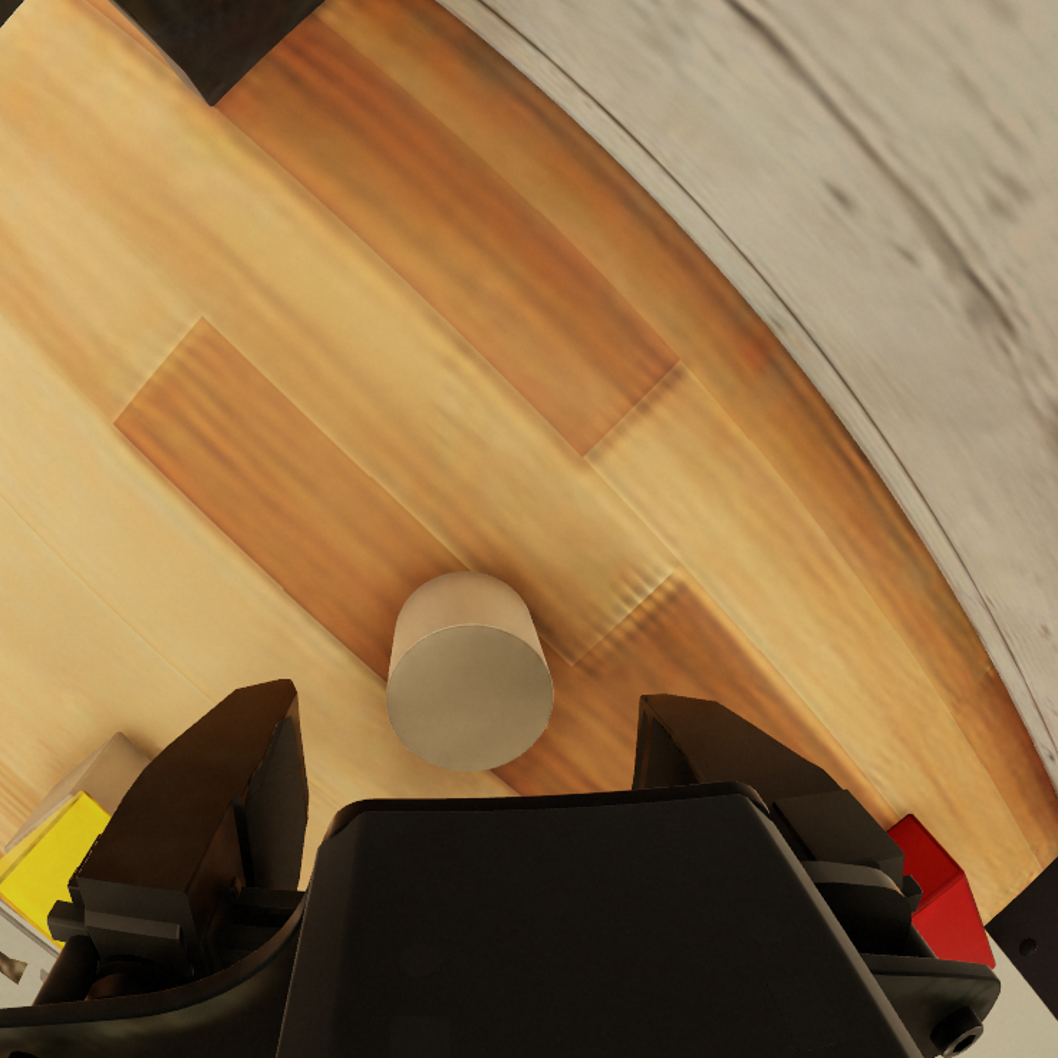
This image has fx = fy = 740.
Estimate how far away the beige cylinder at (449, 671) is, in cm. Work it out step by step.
Real span ≈ 2.7 cm
Endpoints: (389, 671), (549, 671)
Span in the image = 549 − 389 = 160 px
Distance from the camera = focal length × real span / span in the image = 740 × 2.7 / 160 = 12.5 cm
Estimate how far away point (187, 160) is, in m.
0.129
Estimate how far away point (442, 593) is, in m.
0.134
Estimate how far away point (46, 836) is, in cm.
11.9
